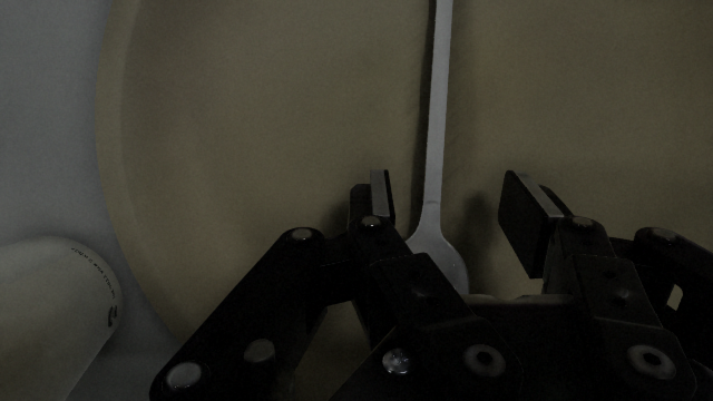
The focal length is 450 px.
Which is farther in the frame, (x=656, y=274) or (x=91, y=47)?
(x=91, y=47)

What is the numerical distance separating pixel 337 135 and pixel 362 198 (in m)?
0.038

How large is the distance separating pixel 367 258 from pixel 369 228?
13 mm

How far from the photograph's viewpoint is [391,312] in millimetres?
105

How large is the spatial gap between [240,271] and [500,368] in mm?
131

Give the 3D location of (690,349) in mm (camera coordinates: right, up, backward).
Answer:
(79, -35, -106)

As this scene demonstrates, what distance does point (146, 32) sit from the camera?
0.151 metres

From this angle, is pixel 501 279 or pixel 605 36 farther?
pixel 501 279

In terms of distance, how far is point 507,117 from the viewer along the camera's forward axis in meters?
0.174

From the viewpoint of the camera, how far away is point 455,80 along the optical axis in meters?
0.171

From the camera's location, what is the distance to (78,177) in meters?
0.180

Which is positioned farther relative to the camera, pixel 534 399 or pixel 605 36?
pixel 605 36

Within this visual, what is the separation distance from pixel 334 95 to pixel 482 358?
125 millimetres

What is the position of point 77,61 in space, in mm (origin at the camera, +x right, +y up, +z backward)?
(-105, 52, -169)

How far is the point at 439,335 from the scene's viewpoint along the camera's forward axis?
7.3 centimetres

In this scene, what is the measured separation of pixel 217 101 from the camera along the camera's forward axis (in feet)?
0.552

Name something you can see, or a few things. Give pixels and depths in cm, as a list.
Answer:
- white plastic spoon (428, 237): 17.8 cm

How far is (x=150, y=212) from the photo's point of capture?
0.526 feet
